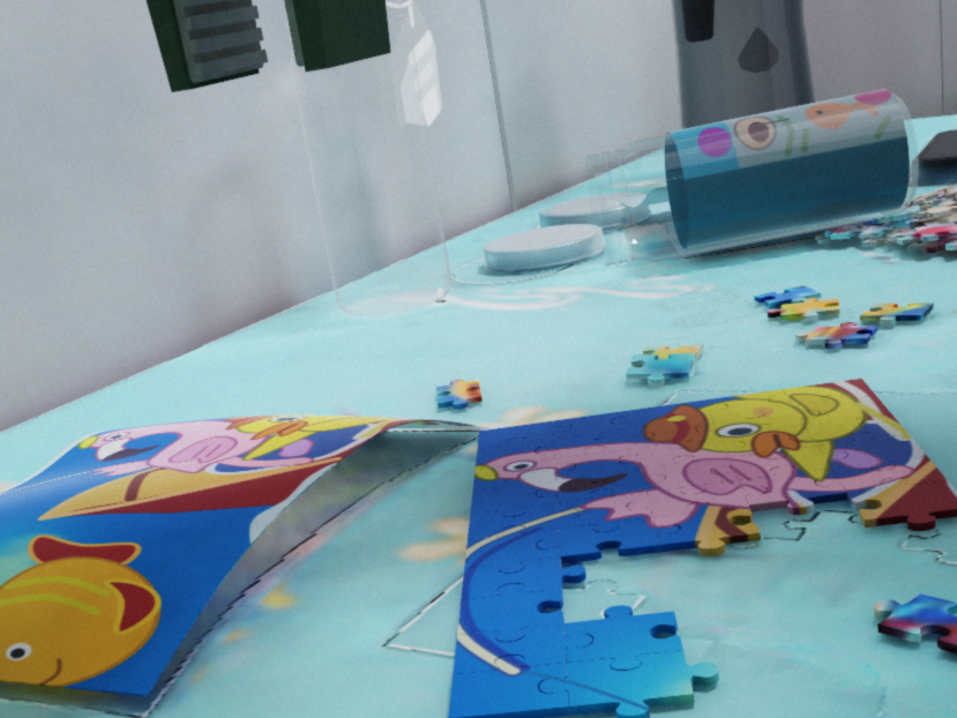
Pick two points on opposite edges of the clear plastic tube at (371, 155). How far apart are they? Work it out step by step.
Real span ≈ 4.7 cm
Endpoints: (310, 167), (429, 144)
Span in the image = sqrt((429 - 310)^2 + (167 - 144)^2) = 121 px
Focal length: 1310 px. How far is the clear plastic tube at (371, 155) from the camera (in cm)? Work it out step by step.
Depth = focal length * real span / span in the image = 1310 * 4.7 / 121 = 50.9 cm
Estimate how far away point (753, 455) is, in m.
0.305
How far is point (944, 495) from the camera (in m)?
0.265
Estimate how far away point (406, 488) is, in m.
0.333
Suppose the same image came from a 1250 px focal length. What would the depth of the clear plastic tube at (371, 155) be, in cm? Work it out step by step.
Depth = focal length * real span / span in the image = 1250 * 4.7 / 121 = 48.6 cm
